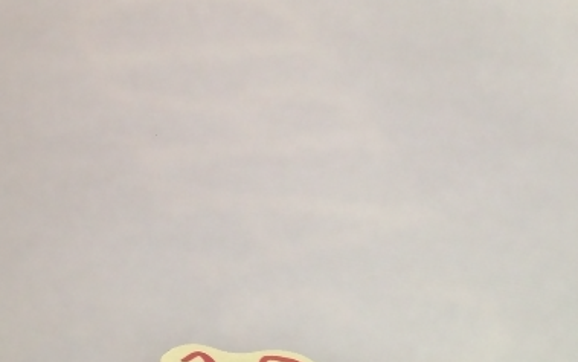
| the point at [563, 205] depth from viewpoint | 29.8 inches |
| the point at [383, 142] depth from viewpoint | 30.4 inches |
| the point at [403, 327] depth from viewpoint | 28.2 inches |
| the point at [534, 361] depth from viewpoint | 28.0 inches |
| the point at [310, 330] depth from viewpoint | 28.1 inches |
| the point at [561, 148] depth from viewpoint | 30.5 inches |
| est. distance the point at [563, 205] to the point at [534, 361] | 2.1 inches |
